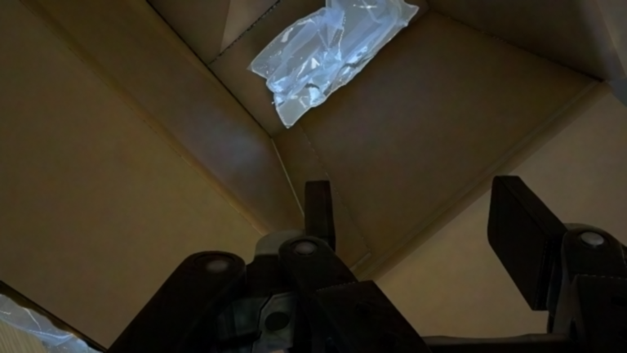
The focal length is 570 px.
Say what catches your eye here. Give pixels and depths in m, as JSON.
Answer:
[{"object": "small plastic packaging", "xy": [347, 31], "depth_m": 0.451}]

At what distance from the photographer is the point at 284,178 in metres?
0.485

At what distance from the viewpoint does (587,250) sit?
0.398 feet

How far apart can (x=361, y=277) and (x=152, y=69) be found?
7.01 inches

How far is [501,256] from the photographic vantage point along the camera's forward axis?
0.161 m

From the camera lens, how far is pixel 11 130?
225mm

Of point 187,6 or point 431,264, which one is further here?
point 187,6

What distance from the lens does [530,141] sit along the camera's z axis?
33.9 centimetres

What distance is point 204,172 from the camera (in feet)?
0.958

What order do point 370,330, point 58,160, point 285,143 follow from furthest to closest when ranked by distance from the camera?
point 285,143 → point 58,160 → point 370,330

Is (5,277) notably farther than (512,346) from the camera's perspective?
Yes

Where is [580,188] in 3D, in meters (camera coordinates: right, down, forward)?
(0.152, 0.007, 0.327)

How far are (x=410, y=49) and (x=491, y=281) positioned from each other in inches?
10.09

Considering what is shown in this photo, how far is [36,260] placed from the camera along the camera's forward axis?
22.5cm

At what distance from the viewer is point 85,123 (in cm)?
24.9

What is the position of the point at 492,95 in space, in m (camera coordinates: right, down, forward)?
(0.122, -0.055, 0.392)

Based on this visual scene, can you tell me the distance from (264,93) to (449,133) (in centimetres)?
21.8

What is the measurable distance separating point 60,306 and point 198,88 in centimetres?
23.1
